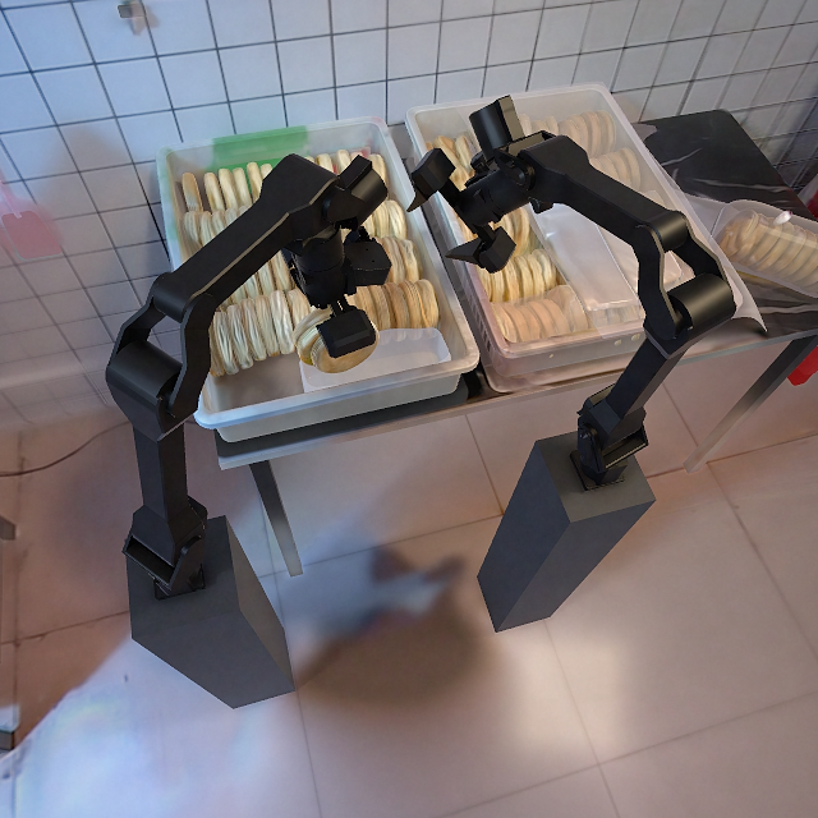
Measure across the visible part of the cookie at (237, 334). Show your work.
Real size ≈ 9.9 cm
Opposite edges: (231, 305), (246, 368)
Size in the image = √((246 - 231)² + (368 - 305)²) = 65 px
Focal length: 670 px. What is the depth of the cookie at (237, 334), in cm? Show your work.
Distance from the camera = focal length · real size / size in the image = 670 · 9.9 / 65 = 102.0 cm
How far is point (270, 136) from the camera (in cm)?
122.2
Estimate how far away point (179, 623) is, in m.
0.887
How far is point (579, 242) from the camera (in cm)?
110.8
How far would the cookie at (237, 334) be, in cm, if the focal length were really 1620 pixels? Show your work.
Distance from the camera = focal length · real size / size in the image = 1620 · 9.9 / 65 = 246.7 cm
